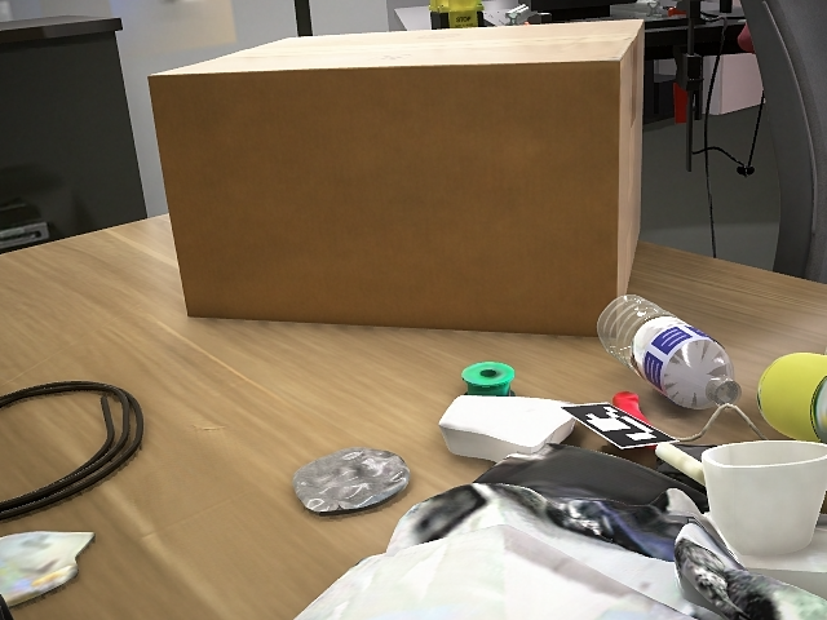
Prompt: The white cup at (782, 499) vs the grey disc at (368, 469), which is nearer the lens?
Response: The white cup

Prompt: How wide is the brown box at (445, 238) from the gripper's point of view?
Response: 485 mm

Prompt: How far are the white block at (523, 419) and the grey disc at (368, 469) from each other?
Response: 124 mm

